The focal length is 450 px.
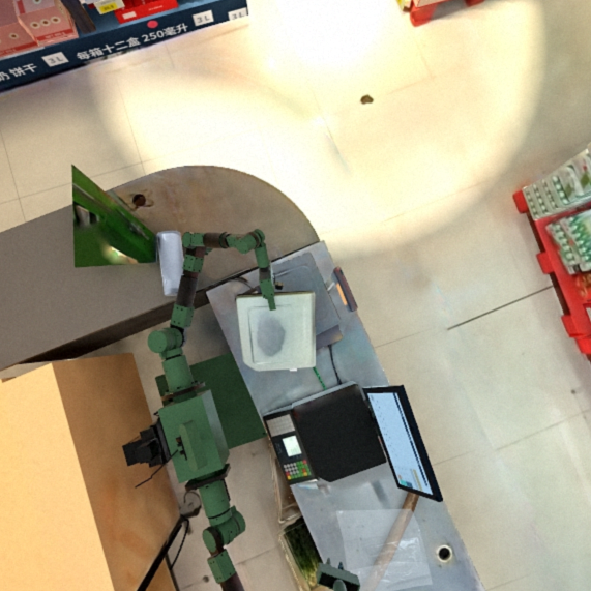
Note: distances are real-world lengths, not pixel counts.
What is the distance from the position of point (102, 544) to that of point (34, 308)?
1.054 meters

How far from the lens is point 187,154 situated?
116.53 inches

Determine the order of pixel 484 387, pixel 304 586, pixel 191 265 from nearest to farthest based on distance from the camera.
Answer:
pixel 191 265 → pixel 304 586 → pixel 484 387

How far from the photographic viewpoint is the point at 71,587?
1877 millimetres

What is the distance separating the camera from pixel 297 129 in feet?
9.796

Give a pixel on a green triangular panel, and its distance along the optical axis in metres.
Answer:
(109, 243), 1.973 metres

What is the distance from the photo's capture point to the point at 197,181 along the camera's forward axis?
2.140 meters

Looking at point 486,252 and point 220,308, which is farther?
point 486,252

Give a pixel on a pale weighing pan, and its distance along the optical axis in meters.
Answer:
(277, 328), 1.751 meters

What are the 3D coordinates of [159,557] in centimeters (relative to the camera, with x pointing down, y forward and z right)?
(131.0, 230.8, -67.8)

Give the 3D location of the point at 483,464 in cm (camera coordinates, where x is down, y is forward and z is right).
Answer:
(105.4, 282.1, 117.8)

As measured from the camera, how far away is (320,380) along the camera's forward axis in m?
2.059

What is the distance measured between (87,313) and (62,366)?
0.255m

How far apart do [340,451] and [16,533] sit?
4.471 feet

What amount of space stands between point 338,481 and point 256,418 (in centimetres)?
69.6

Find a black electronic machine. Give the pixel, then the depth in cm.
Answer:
(326, 433), 191.6 cm

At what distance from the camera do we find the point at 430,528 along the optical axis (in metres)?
2.017

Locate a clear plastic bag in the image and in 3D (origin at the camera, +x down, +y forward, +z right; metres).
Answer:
(374,549), at (1.088, 1.956, 0.339)

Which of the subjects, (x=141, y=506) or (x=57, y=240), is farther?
(x=141, y=506)

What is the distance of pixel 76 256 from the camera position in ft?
6.306

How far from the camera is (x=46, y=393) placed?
1943 millimetres
